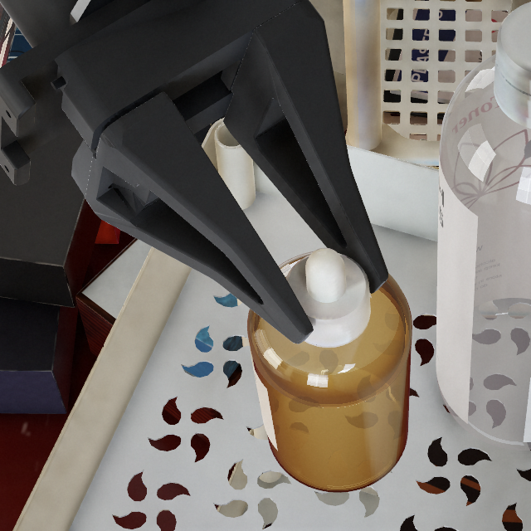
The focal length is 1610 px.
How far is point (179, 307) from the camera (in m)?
0.664
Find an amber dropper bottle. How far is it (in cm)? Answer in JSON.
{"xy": [319, 392], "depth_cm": 46.0}
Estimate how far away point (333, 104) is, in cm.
44.3
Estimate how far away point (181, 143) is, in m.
0.428
